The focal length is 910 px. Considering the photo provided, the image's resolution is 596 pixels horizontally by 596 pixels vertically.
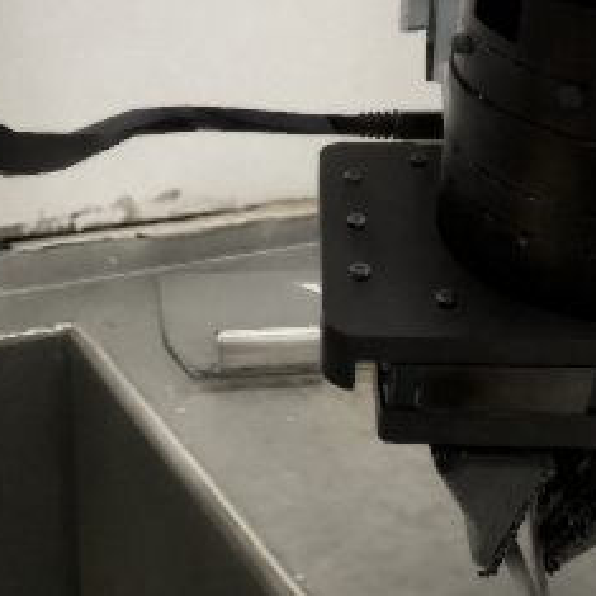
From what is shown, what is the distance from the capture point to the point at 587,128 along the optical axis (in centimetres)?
13.4

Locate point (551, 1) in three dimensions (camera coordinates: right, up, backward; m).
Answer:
(0.036, 0.042, -0.127)

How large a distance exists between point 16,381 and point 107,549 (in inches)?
3.53

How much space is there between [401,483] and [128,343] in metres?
0.153

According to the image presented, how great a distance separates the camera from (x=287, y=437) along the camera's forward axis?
352mm

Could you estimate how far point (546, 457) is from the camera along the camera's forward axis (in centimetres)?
16.8

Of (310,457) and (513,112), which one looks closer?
(513,112)

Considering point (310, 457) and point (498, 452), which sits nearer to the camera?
point (498, 452)

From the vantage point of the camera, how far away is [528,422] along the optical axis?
6.39 inches

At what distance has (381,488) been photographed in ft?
1.067

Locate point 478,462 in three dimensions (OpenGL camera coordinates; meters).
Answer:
(0.033, -0.030, -0.169)

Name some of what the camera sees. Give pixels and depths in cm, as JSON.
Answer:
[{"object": "flat grey sheet", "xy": [265, 320], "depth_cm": 44.4}]

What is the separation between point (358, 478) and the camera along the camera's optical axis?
330 mm

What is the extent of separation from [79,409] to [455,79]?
32.9 centimetres

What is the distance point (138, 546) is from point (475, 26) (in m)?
0.301

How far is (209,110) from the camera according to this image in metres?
0.221

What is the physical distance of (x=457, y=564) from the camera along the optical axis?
0.291 m

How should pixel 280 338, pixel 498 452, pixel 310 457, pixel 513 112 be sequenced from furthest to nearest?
pixel 280 338
pixel 310 457
pixel 498 452
pixel 513 112
